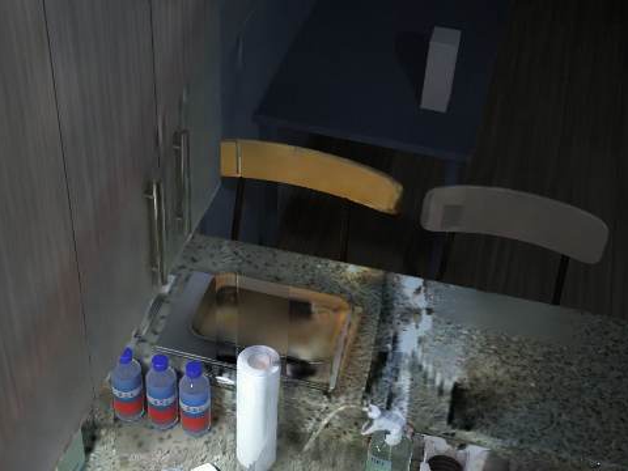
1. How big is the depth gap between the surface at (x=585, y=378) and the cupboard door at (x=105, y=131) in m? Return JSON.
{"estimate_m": 0.87}
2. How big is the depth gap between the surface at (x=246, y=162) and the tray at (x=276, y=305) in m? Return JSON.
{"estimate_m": 0.35}
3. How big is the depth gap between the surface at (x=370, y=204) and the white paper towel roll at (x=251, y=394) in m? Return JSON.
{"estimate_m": 0.61}
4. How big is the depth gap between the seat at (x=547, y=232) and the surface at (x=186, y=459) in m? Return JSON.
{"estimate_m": 0.39}
